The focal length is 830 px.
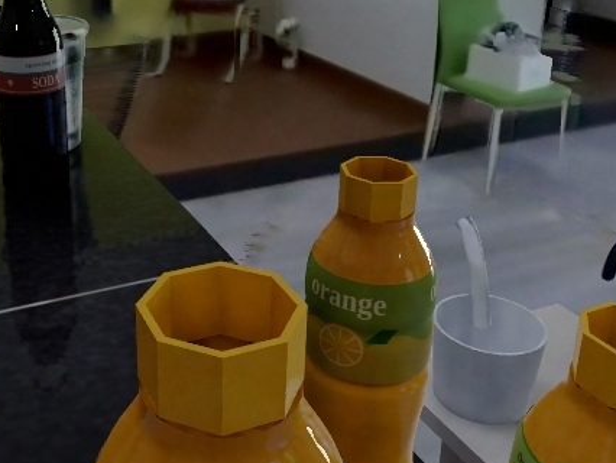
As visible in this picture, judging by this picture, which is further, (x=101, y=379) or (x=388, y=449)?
(x=101, y=379)

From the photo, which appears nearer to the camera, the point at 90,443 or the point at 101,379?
the point at 90,443

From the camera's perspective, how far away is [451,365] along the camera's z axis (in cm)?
110.5

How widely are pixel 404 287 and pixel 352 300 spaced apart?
0.018 meters

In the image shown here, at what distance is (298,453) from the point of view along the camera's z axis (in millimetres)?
136

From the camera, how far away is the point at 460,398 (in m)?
1.119

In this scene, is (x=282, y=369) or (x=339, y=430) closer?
(x=282, y=369)

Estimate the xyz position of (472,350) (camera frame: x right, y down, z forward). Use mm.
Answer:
(193, 139, 1075)

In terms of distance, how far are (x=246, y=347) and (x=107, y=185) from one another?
56.5cm

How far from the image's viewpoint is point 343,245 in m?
0.296

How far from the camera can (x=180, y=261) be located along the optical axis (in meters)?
0.561

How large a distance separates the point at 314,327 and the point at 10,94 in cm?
38.5

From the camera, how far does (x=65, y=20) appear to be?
71.7 cm

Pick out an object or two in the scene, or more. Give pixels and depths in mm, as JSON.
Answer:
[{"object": "dark cola bottle", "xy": [28, 168], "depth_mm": 620}]

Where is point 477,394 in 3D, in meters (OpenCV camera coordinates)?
(0.203, 0.195, 1.103)

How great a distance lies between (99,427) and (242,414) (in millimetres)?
305

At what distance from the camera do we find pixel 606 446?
0.212 metres

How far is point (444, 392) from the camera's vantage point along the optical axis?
3.731 ft
